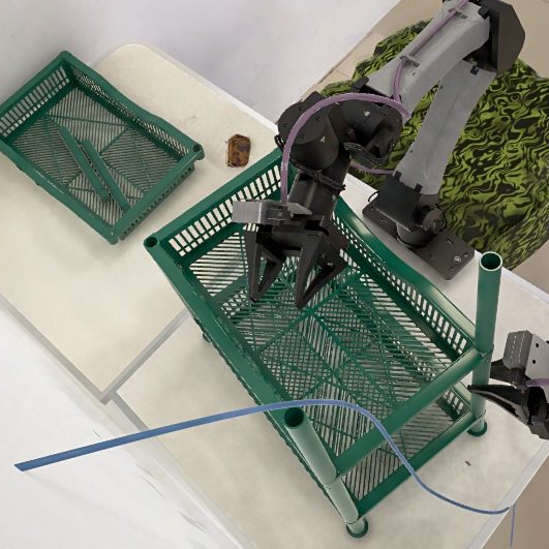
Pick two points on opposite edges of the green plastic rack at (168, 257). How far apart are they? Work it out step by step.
Actual size ≈ 25.1 cm
Opposite edges: (253, 399), (394, 253)
Apparent size = sqrt((394 - 253)^2 + (399 - 253)^2) = 203 px
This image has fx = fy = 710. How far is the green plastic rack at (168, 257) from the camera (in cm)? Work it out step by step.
Depth = focal length * actual size / apparent size = 710 * 25.1 / 203 = 87.8 cm
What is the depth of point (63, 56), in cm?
144.8
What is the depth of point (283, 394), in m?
0.869
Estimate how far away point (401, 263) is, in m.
0.883
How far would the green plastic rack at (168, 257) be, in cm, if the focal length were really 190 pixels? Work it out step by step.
Depth = focal length * actual size / apparent size = 190 * 25.1 / 203 = 23.5 cm
